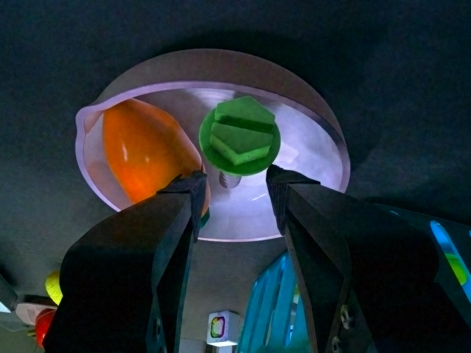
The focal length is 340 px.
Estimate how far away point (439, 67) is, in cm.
13.2
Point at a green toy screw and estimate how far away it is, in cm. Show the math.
Pixel: (242, 126)
Edges: (205, 157), (275, 117)
Size in pixels = sqrt((275 - 205)^2 + (157 - 117)^2) = 81 px
Actual size: about 3.1 cm
Distance from the camera = focal length * actual size / size in pixels = 340 * 3.1 / 81 = 13.0 cm
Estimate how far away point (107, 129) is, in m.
0.13
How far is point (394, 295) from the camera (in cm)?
7.1
